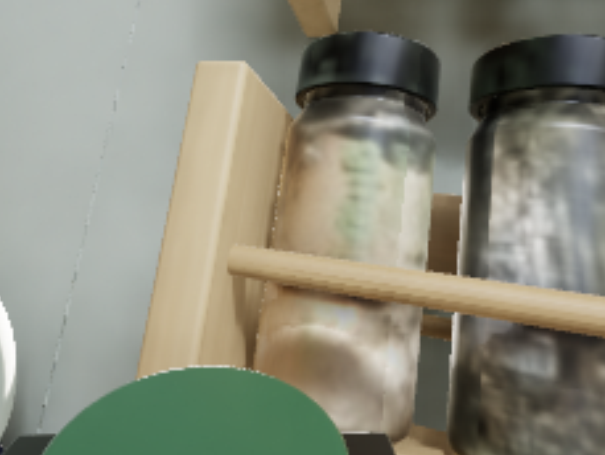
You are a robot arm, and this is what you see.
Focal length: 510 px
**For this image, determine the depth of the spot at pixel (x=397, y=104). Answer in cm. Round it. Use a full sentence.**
From the lens, the spot at pixel (x=397, y=104) is about 14 centimetres away.

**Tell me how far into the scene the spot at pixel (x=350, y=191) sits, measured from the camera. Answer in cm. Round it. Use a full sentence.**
The depth of the spot at pixel (x=350, y=191) is 13 centimetres.

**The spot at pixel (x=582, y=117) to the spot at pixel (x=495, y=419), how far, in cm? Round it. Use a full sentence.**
distance from the spot at pixel (x=582, y=117) to the spot at pixel (x=495, y=419) is roughly 7 centimetres

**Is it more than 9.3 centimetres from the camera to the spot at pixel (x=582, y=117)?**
yep

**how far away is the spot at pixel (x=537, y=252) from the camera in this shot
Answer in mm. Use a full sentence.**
Looking through the camera, the spot at pixel (x=537, y=252) is about 125 millimetres away.

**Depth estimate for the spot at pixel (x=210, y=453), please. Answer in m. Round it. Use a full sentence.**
Along the camera's viewing axis, the spot at pixel (x=210, y=453) is 0.06 metres out.

